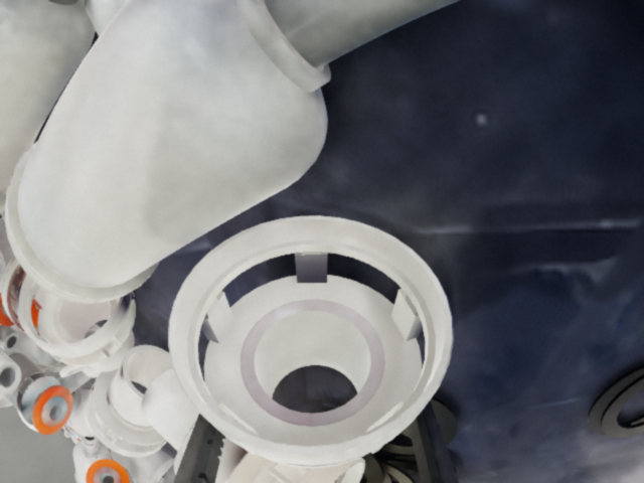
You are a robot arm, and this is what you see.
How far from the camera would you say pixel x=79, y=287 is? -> The camera is 10.4 cm from pixel x=79, y=287.
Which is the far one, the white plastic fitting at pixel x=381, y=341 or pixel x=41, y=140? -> The white plastic fitting at pixel x=381, y=341 is further.
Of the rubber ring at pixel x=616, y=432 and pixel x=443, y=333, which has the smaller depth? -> pixel x=443, y=333
